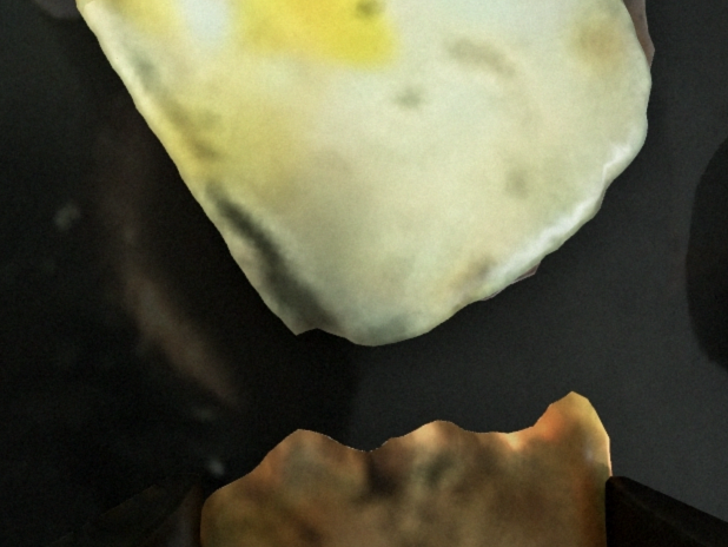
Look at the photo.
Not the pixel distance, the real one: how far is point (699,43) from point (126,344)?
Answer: Best guess: 142 mm.
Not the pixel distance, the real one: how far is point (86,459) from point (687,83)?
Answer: Best guess: 156 mm.
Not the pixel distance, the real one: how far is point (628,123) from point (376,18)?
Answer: Best guess: 53 mm.
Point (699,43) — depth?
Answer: 150 mm, roughly.
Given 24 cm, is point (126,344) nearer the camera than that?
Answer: yes
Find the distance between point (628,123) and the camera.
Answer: Around 132 mm.
